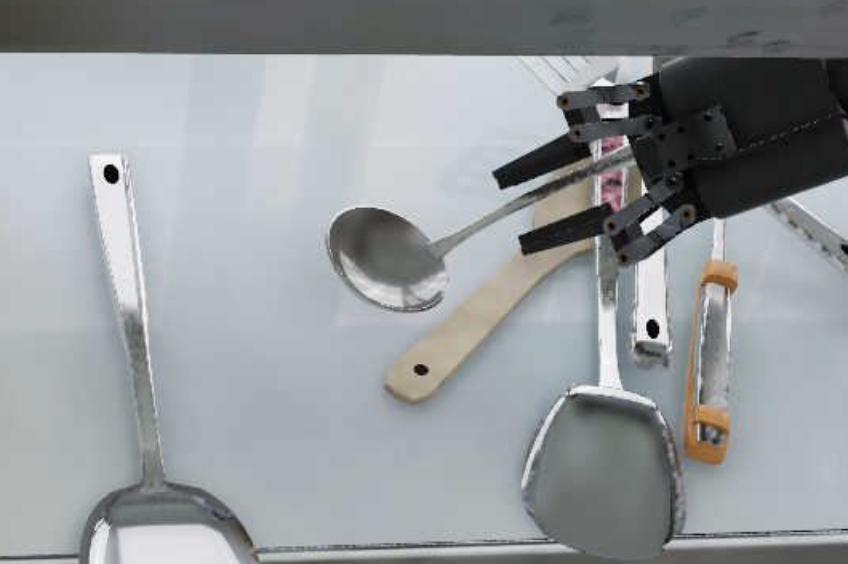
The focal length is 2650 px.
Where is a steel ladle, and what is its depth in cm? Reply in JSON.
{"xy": [711, 323], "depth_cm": 158.3}
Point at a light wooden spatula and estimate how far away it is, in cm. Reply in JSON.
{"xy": [421, 368], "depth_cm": 154.8}
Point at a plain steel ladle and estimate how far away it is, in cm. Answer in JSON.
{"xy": [402, 267], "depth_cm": 154.8}
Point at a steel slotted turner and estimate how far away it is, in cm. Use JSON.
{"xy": [653, 283], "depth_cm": 159.0}
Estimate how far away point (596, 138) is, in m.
1.515
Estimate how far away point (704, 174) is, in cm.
148.5
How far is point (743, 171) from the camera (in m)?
1.474
